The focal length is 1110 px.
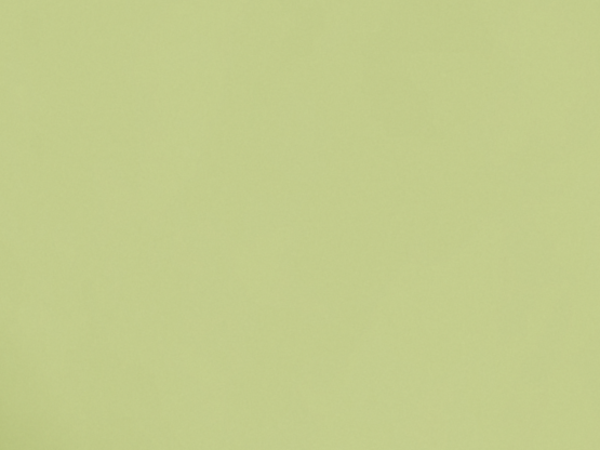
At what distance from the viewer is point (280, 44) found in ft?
0.69

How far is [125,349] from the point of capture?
0.18 meters

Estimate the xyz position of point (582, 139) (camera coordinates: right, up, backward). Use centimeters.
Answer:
(5.9, 1.8, -24.3)

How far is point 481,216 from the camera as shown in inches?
8.91

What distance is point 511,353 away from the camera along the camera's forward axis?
0.736 feet

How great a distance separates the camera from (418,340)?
21.4 cm

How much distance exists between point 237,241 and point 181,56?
0.114 ft

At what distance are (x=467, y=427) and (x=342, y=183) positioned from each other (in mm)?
52

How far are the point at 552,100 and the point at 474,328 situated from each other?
5.4cm

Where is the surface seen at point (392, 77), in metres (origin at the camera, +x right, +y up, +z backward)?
(0.018, 0.029, -0.221)

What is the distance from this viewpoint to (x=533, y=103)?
23.8 centimetres

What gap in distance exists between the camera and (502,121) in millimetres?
233

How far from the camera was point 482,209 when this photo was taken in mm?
227

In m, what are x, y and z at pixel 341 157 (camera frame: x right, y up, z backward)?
(0.008, 0.013, -0.212)

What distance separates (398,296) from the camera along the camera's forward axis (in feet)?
0.70
